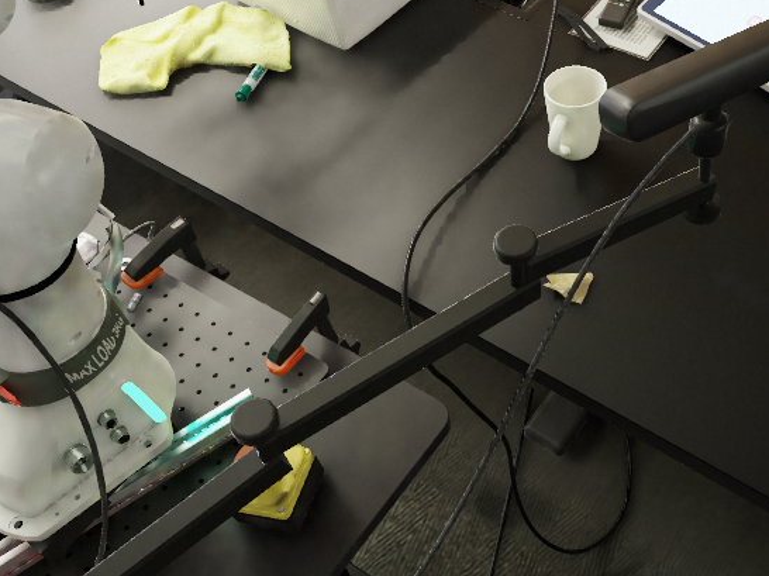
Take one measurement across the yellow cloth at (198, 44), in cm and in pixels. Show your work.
True span ≈ 30.1 cm
Edge pixels: (100, 59), (287, 31)
Apparent span = √((287 - 100)² + (59 - 31)²) = 189 px
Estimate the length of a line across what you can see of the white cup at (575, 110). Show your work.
True span ≈ 12.6 cm
Edge pixels: (575, 66), (575, 160)
Apparent span = 160 - 66 = 94 px
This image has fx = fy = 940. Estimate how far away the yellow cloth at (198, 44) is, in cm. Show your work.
Depth = focal length · true span / apparent span = 940 · 30.1 / 189 = 149.7 cm
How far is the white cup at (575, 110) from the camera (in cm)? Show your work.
Depth = focal length · true span / apparent span = 940 · 12.6 / 94 = 126.0 cm
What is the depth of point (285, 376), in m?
1.027
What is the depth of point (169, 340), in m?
1.071
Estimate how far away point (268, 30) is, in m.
1.505
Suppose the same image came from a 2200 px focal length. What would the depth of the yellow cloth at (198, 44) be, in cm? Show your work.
Depth = focal length · true span / apparent span = 2200 · 30.1 / 189 = 350.4 cm
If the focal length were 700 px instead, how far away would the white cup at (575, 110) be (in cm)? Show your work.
Depth = focal length · true span / apparent span = 700 · 12.6 / 94 = 93.8 cm
